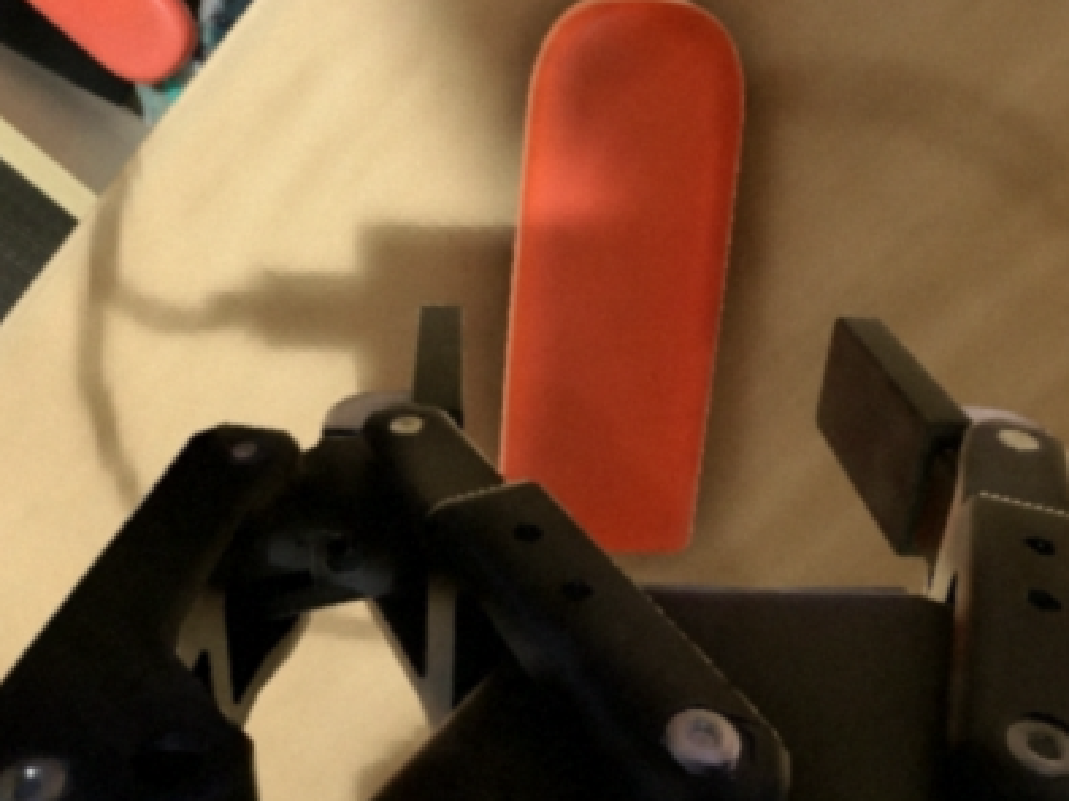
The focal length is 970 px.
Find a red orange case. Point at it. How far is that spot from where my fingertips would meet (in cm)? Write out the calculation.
Where the fingertips would meet: pixel (641, 350), depth ~ 17.1 cm
Red orange case: pixel (599, 328), depth ~ 19.2 cm
Forward = object depth - fingertip depth = 19.2 - 17.1 = 2.1 cm
Right of the fingertips ~ -0.5 cm
Down from the fingertips ~ -0.3 cm
Total distance = sqrt(forward**2 + right**2 + down**2) = sqrt(2.1**2 + (-0.5)**2 + (-0.3)**2) = 2.2 cm
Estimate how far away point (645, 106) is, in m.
0.176
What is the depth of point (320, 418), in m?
0.223
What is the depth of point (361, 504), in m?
0.115
